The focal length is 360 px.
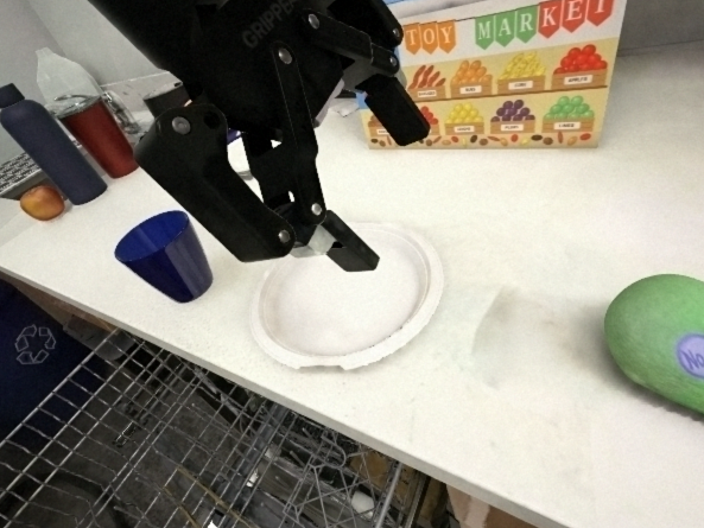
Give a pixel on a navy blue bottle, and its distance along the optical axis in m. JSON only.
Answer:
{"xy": [76, 185], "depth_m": 0.662}

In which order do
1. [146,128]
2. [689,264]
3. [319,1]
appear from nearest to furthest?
1. [319,1]
2. [689,264]
3. [146,128]

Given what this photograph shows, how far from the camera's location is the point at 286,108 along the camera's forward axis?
130 millimetres

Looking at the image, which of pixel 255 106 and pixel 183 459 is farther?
pixel 183 459

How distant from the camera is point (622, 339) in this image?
205mm

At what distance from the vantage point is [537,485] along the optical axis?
20.5 cm

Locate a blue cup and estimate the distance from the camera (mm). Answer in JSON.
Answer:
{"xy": [165, 254], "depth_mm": 334}

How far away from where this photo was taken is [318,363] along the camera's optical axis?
0.887 ft

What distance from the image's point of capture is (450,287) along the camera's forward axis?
0.314 m

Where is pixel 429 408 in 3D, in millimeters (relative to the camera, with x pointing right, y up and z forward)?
(50, -95, 247)

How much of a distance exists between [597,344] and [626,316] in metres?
0.054

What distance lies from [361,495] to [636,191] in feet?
2.136

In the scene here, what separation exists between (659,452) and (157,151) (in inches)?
10.77

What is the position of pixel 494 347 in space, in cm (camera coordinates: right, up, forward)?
(10.0, -5.8, 26.7)

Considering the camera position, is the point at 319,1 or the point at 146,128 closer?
the point at 319,1

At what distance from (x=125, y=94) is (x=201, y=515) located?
4.076 ft

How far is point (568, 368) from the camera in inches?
9.61

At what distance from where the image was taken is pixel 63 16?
3.363 ft

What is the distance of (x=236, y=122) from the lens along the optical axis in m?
0.139

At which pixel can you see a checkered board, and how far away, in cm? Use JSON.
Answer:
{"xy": [1, 177], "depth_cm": 99.1}

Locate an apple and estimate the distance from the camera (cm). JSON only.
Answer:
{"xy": [43, 198], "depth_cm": 64.0}
